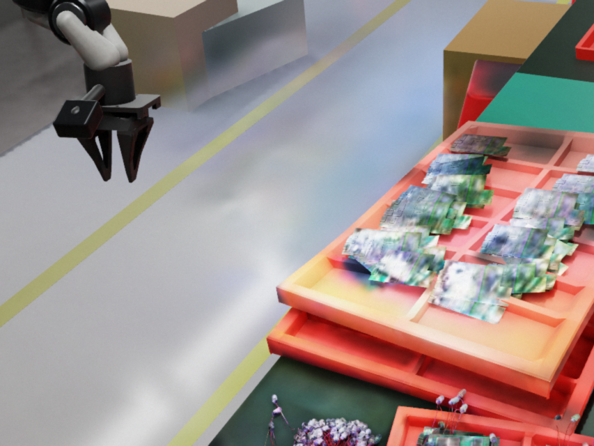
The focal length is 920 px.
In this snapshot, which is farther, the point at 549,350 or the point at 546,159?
the point at 546,159

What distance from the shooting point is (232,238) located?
2.77m

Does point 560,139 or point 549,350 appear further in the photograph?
point 560,139

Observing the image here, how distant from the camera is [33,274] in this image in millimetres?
2690

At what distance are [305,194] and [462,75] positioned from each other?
636 millimetres

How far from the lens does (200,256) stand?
270.2cm

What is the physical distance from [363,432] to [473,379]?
161mm

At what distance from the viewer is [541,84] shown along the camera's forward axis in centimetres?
183.4

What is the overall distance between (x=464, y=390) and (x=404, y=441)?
0.09 metres

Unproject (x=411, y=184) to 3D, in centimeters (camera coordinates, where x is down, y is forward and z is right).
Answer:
(-5.9, 140.1, 17.6)

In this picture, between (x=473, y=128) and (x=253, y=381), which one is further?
(x=253, y=381)

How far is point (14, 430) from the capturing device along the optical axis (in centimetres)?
214.5

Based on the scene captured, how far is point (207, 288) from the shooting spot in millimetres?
2564

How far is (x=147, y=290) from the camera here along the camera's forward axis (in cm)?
257.8

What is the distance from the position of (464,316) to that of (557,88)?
842 mm

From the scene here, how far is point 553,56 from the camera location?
1.95 m

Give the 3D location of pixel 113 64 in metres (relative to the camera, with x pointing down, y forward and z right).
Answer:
(-0.182, 1.048, -0.211)

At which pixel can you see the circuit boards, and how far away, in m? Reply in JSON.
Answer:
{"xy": [412, 216], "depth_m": 1.297}
